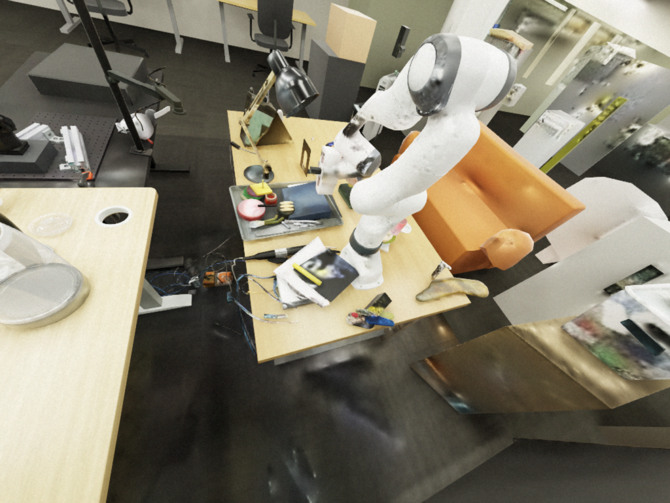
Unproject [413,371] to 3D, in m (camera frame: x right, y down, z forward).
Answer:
(0.506, 0.776, 1.445)

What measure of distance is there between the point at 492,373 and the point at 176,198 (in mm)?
2377

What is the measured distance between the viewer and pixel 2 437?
0.410 metres

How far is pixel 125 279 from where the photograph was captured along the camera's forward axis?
61.8cm

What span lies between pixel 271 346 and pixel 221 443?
785 mm

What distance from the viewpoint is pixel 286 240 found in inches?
36.56

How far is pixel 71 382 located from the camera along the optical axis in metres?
0.474

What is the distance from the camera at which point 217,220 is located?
1.787 meters

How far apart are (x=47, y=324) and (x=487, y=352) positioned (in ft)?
4.737

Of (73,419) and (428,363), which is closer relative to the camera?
(73,419)

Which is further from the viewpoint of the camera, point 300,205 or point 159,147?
point 159,147

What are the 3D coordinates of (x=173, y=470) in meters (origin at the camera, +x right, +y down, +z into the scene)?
(-0.697, 0.942, 0.962)

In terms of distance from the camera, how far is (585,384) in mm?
789

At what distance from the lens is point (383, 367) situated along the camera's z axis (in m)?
1.418

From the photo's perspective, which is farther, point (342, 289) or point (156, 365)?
point (156, 365)

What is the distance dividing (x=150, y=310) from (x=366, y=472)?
142.8cm

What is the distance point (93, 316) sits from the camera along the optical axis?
1.812ft
